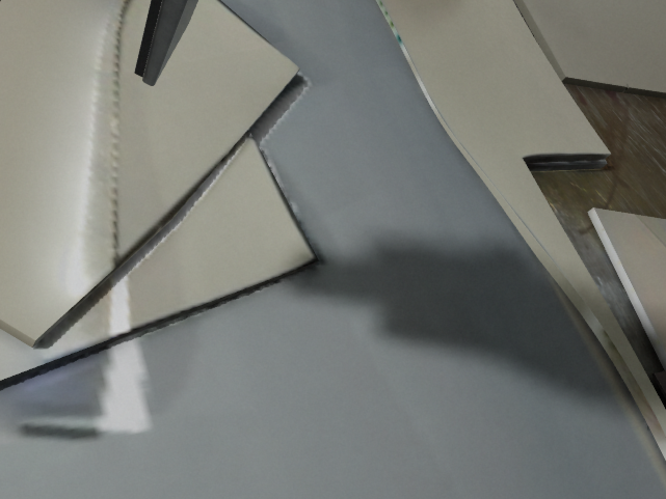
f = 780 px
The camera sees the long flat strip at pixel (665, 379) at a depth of 64.9 cm.
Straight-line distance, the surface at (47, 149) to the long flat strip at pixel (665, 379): 51.2 cm.
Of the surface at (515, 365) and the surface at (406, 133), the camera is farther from the surface at (406, 133).
